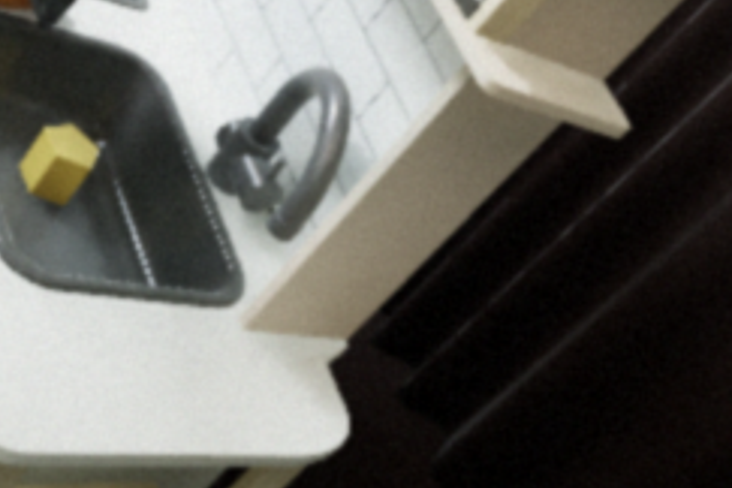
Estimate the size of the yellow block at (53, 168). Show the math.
Physical span ≈ 5.4 cm
Endpoints: (33, 195), (80, 132)
Apparent span = √((80 - 33)² + (195 - 132)²) = 79 px
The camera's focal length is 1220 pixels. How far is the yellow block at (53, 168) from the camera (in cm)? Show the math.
Distance from the camera = focal length × physical span / apparent span = 1220 × 5.4 / 79 = 83.4 cm
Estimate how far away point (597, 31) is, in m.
0.679
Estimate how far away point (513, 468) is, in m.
1.690
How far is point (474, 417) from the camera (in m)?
1.769
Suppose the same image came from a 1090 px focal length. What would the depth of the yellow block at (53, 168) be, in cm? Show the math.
Distance from the camera = focal length × physical span / apparent span = 1090 × 5.4 / 79 = 74.5 cm
